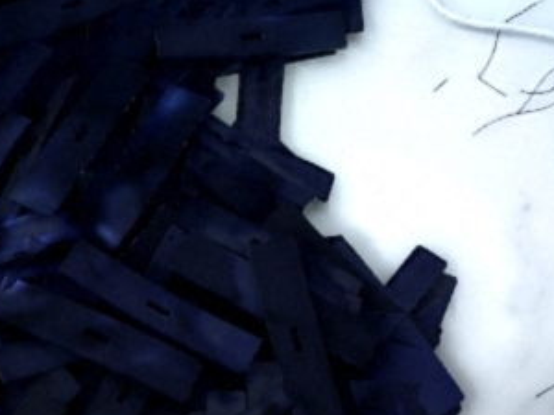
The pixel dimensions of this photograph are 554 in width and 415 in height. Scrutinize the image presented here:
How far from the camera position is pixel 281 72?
1122 mm

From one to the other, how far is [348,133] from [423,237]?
6.4cm

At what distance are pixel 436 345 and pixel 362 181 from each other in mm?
92

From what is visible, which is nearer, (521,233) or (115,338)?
(115,338)

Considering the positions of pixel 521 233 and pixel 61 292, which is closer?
pixel 61 292

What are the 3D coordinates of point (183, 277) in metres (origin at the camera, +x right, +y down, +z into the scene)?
(-0.042, 0.031, 1.049)

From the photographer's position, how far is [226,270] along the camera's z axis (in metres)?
1.05

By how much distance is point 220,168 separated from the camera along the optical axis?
109.3 cm

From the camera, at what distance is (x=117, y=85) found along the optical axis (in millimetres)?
1082

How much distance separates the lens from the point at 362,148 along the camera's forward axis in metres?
1.11

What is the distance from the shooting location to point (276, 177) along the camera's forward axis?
42.97 inches

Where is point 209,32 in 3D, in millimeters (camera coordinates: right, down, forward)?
(-32, -84, 1120)

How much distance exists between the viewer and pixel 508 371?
3.500ft

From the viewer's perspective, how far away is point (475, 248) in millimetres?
1092

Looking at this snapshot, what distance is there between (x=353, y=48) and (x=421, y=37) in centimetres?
3.4

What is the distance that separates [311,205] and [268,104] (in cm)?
5.5

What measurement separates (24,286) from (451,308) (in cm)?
19.9

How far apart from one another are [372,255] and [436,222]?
3.5cm

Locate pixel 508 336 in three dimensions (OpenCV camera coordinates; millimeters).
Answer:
(106, 59, 1074)

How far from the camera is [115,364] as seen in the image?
1.01m
